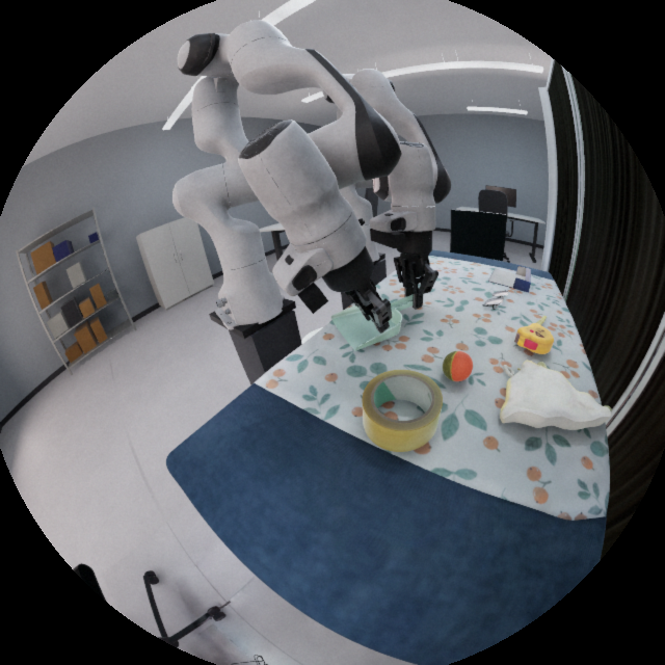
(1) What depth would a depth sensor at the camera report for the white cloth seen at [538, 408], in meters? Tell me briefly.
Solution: It's roughly 0.227 meters from the lens.
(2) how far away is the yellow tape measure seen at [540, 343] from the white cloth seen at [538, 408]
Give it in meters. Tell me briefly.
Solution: Best guess: 0.181 meters.
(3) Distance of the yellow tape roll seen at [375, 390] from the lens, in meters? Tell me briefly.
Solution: Around 0.296 meters.
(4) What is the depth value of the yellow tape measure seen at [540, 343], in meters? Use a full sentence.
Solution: The yellow tape measure seen at [540, 343] sits about 0.337 meters away.
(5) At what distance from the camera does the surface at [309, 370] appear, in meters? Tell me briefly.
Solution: 0.417 meters from the camera.
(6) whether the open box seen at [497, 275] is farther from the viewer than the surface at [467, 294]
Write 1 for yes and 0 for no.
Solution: 1
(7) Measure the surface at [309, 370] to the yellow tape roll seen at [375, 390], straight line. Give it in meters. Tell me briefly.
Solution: That's roughly 0.154 meters.
